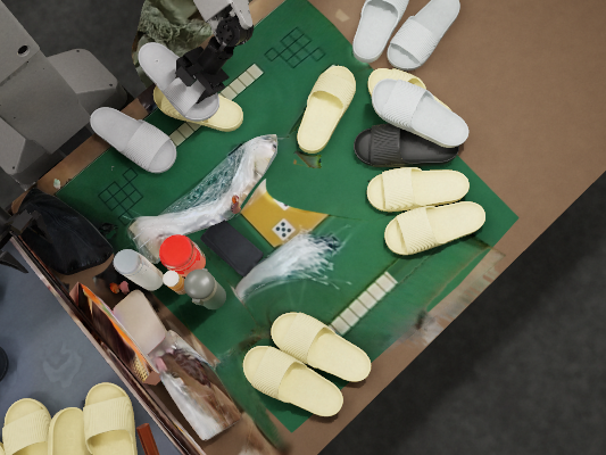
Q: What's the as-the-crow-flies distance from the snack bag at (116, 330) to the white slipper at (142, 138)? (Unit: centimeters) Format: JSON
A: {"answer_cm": 51}
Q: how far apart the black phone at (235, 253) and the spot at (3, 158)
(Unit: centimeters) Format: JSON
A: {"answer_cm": 100}
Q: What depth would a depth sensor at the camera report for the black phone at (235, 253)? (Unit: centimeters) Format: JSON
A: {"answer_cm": 164}
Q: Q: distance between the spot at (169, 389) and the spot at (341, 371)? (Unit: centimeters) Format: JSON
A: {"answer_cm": 41}
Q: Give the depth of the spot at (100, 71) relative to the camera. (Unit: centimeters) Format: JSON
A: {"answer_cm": 219}
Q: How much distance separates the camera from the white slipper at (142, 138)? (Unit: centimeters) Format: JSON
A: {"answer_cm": 166}
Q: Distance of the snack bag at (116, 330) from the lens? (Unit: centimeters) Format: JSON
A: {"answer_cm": 145}
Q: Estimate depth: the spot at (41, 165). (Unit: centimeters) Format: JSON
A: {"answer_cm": 218}
